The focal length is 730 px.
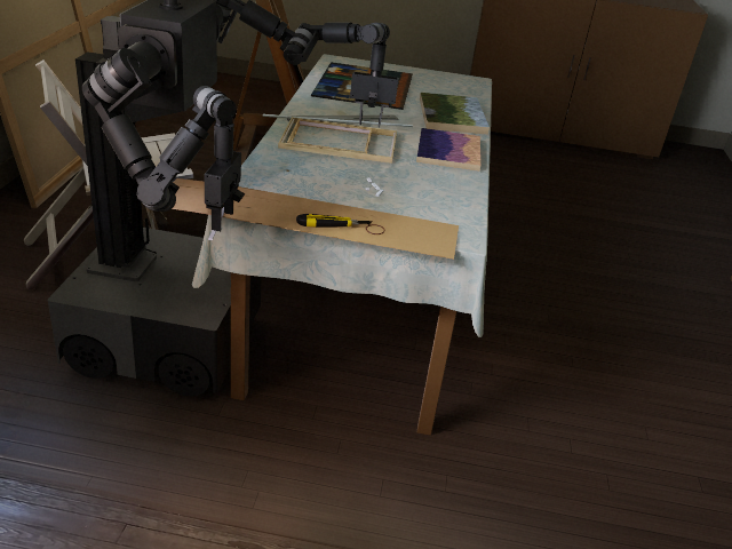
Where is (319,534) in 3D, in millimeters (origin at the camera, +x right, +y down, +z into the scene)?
(-135, 757, 2113)

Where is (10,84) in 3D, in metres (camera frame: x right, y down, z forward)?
(-1.615, -0.866, 3.301)

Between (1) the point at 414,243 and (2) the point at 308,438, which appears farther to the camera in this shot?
(2) the point at 308,438

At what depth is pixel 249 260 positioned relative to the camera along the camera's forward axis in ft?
7.006

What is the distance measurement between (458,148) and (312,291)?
37.20 inches

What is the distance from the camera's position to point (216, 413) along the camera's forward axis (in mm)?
2477

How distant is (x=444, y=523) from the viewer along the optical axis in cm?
219.1

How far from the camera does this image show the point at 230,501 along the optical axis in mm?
2179

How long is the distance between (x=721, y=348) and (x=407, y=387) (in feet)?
4.667

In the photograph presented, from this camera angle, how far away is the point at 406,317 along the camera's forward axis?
3052mm

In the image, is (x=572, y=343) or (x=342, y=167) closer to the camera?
(x=342, y=167)

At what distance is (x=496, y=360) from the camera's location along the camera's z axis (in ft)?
9.415

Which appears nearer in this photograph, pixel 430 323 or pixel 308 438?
pixel 308 438

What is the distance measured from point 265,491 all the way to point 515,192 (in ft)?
8.328

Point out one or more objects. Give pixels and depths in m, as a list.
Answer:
- green painting [466,114]: 2.859 m
- white slatted chair [52,104]: 2.548 m
- long light-brown board [445,239]: 2.065 m
- purple painting [442,142]: 2.619 m

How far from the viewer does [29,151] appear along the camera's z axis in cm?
344.9

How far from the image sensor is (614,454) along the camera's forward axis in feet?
8.215

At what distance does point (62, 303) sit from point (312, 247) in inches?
35.13
